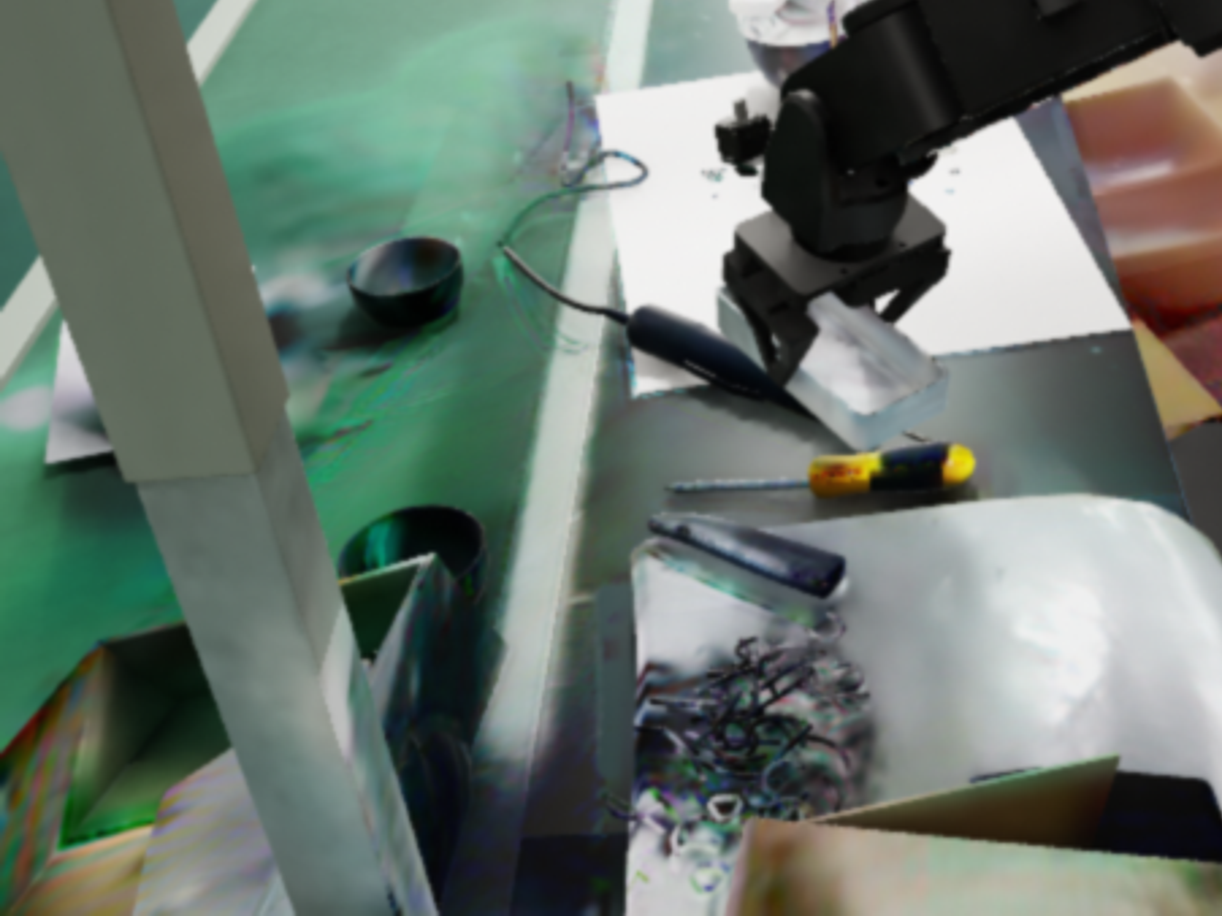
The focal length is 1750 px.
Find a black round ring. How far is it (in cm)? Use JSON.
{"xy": [434, 258], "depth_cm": 136.2}
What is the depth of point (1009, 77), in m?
0.786
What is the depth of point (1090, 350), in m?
1.172
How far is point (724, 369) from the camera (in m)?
1.163
